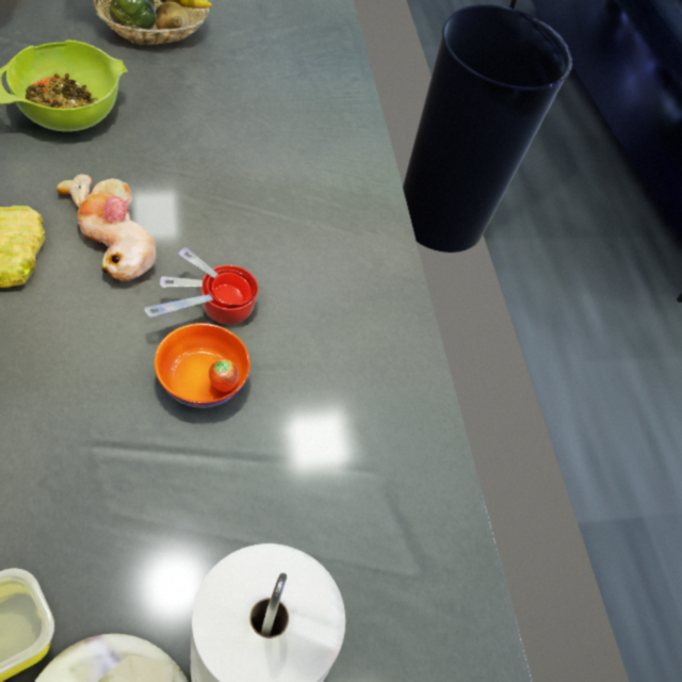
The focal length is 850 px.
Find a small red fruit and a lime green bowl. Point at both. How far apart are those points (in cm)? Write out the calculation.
Small red fruit: pixel (223, 380), depth ~ 124.0 cm
Lime green bowl: pixel (86, 64), depth ~ 157.1 cm
Gap across the image ~ 64.3 cm
Depth gap = 157.1 - 124.0 = 33.1 cm
Total distance = sqrt(gap across the image**2 + depth gap**2) = sqrt(64.3**2 + 33.1**2) = 72.3 cm
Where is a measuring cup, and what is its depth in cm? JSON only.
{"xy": [189, 302], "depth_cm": 130.4}
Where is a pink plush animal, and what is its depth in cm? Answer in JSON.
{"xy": [97, 218], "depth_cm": 137.3}
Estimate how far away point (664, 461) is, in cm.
244.6
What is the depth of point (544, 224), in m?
2.913
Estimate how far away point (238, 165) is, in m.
1.561
